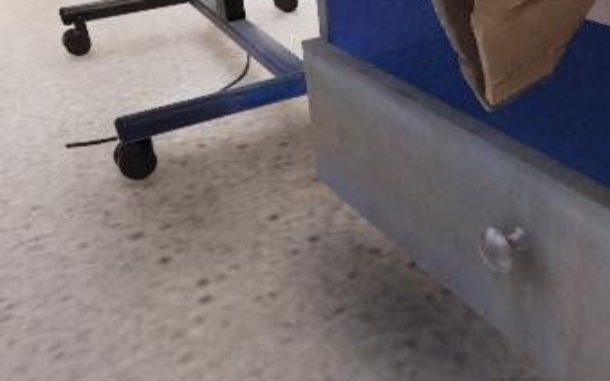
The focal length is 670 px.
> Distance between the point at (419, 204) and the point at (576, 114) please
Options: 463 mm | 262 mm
262 mm
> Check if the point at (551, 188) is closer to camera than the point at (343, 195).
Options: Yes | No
Yes
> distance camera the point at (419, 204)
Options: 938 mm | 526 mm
526 mm
